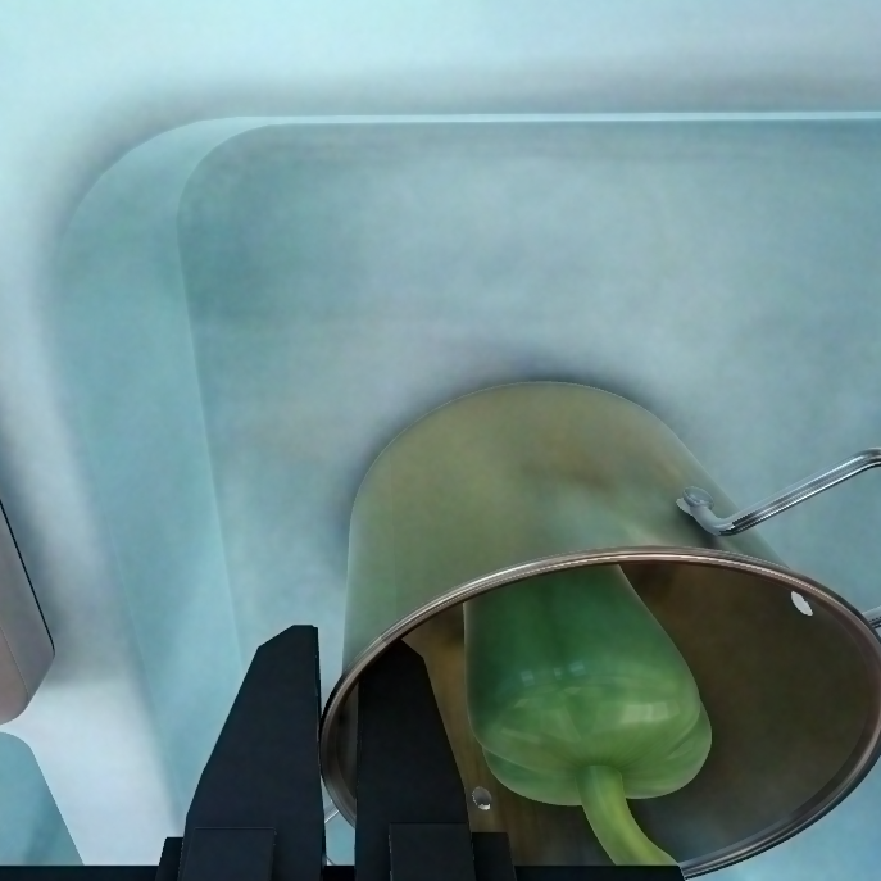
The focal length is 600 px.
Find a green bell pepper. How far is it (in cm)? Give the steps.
Location: (590, 644)
Edge pixels: (487, 763), (697, 687)
Apparent size = sqrt((697 - 487)**2 + (763 - 687)**2) = 223 px
Real size ~ 4.4 cm
Distance = focal length * real size / apparent size = 600 * 4.4 / 223 = 11.8 cm
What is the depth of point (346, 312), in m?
0.136
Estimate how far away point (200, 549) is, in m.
0.142
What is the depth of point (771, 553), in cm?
10.0
